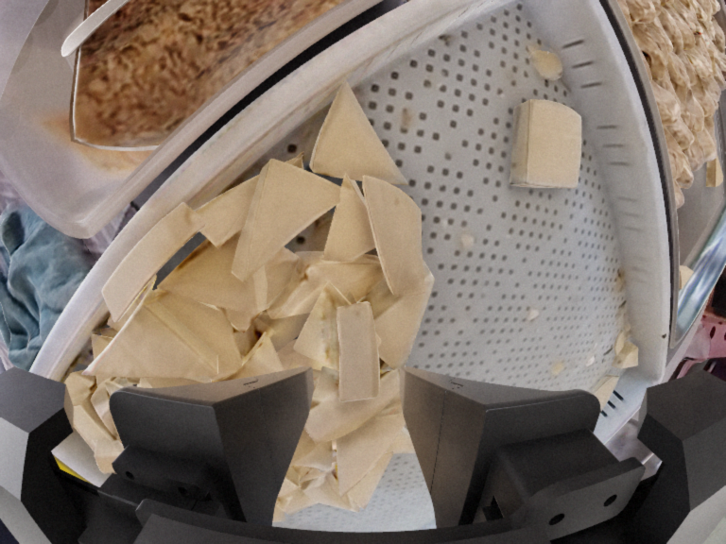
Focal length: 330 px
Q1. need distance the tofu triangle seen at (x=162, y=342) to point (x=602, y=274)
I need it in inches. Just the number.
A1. 12.8

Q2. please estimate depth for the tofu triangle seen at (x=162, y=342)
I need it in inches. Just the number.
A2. 4.7

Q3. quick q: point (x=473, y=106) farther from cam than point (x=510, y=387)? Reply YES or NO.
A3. YES

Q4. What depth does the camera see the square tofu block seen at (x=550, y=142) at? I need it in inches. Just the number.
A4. 6.6

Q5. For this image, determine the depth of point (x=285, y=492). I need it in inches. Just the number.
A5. 7.8

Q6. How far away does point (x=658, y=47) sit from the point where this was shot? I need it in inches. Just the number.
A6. 5.6

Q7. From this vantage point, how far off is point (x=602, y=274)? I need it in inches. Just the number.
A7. 9.5

